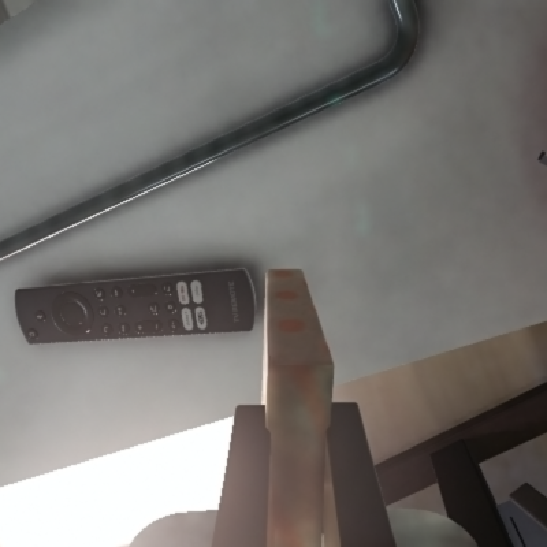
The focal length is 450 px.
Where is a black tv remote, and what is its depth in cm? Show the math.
Position in the image: (224, 307)
Edges: (133, 277), (138, 337)
Apparent size = √((138 - 133)² + (337 - 277)²) = 60 px
Actual size ≈ 3.8 cm
Depth = focal length · actual size / apparent size = 450 · 3.8 / 60 = 28.5 cm
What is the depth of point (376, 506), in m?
0.063
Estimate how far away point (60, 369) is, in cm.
31.5
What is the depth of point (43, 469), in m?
0.337
